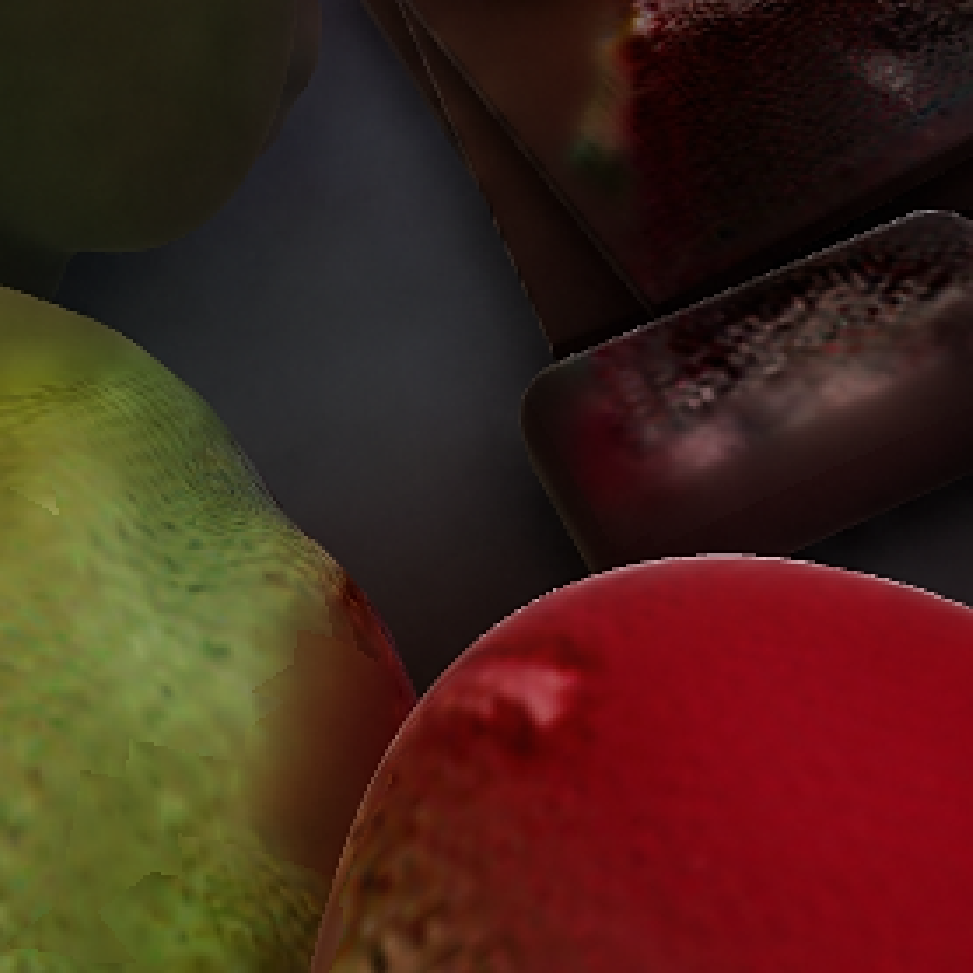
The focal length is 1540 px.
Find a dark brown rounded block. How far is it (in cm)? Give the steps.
Location: (638, 470)
Edges: (751, 280), (853, 524)
Apparent size = √((853 - 751)² + (524 - 280)²) = 264 px
Actual size ≈ 4.5 cm
Depth = focal length · actual size / apparent size = 1540 · 4.5 / 264 = 26.2 cm
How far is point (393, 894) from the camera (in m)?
0.129
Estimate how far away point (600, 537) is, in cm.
24.2
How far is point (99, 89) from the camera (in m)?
0.213
